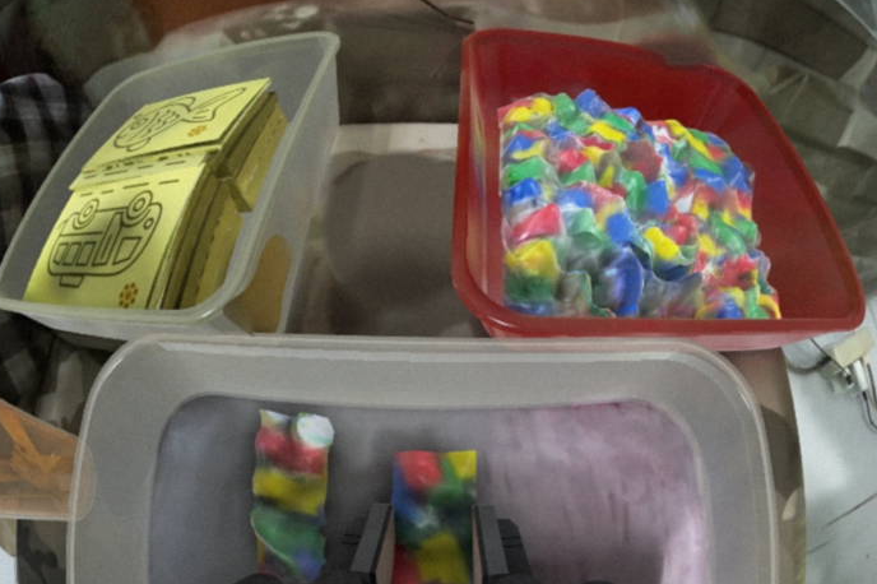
(1) gripper to the yellow fish card near (214, 103): go left or go right?
Solution: left
(2) Along the hand's own axes, what displacement gets it to the clear card tub near (281, 241)?
Solution: left by 65 millimetres, then up by 99 millimetres, then forward by 48 millimetres
(3) In the wrist camera, up or down from the end effector centerline, how far is the yellow fish card near (214, 103)?
Solution: up by 196 millimetres
(4) Distance of the yellow fish card near (214, 103) from the lens?
Solution: about 199 millimetres
